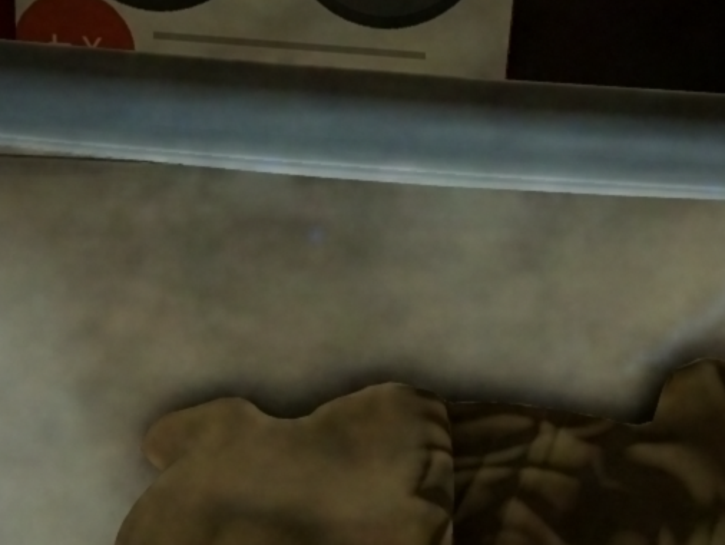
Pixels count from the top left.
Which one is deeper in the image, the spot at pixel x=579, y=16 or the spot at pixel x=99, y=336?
The spot at pixel x=99, y=336
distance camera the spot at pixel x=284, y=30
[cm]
Roughly 11.4 cm
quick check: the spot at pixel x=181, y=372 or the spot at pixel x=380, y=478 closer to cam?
The spot at pixel x=380, y=478
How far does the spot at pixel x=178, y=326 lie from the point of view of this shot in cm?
Roughly 16.8 cm
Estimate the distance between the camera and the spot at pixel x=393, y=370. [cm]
Roughly 16.6 cm
